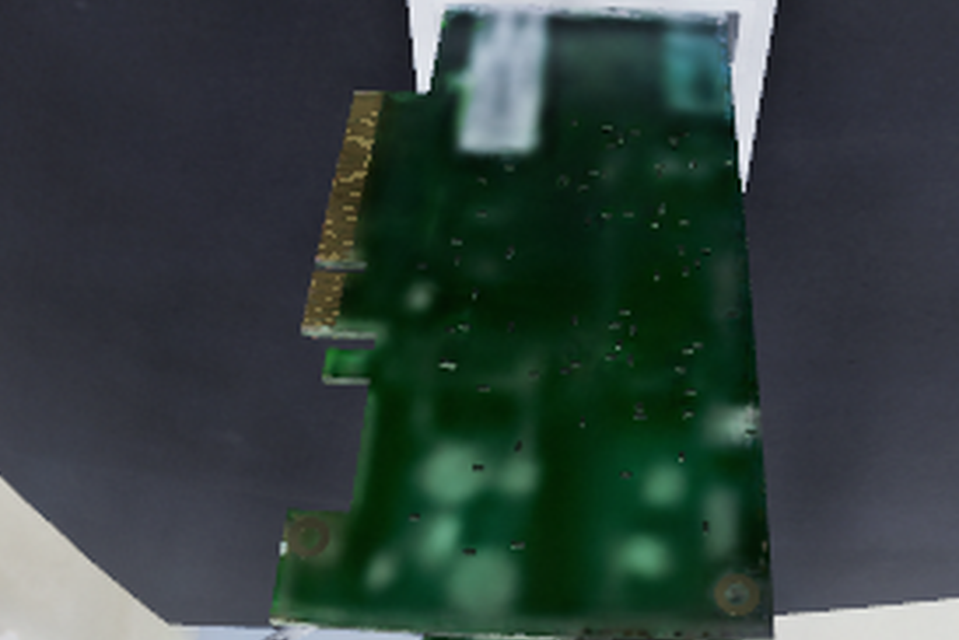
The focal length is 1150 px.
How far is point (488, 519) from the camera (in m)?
0.143
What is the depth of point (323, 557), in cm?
13.9
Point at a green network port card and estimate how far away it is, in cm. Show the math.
Position in the image: (572, 197)
Edges: (304, 309), (755, 348)
Apparent size = √((755 - 304)² + (348 - 309)²) = 453 px
True size ≈ 6.6 cm
Distance = focal length · true size / apparent size = 1150 · 6.6 / 453 = 16.8 cm
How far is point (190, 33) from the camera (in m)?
0.256
